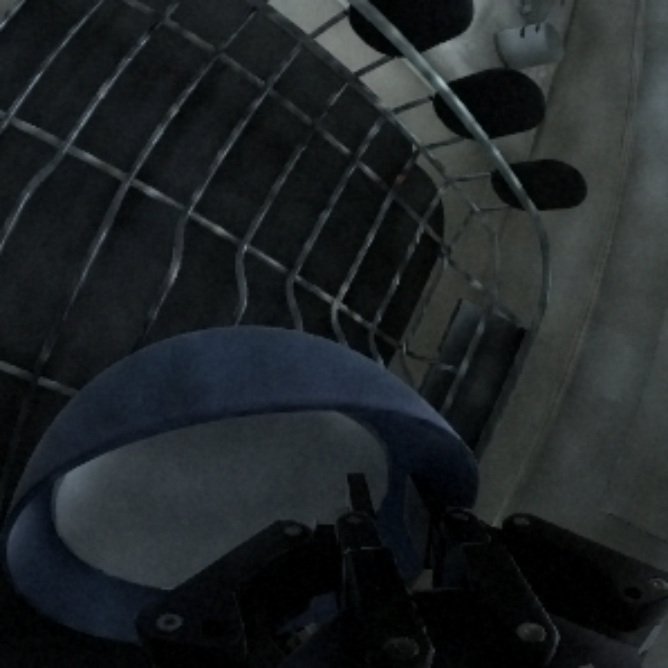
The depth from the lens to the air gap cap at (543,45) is 297 mm.
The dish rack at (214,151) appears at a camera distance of 202 mm.
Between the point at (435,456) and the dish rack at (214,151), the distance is 179 mm.
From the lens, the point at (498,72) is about 160 mm away.
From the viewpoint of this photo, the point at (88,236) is 175 mm away.
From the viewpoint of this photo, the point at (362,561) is 87 mm away.
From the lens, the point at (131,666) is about 149 mm away.
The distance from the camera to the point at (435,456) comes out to 155 mm.
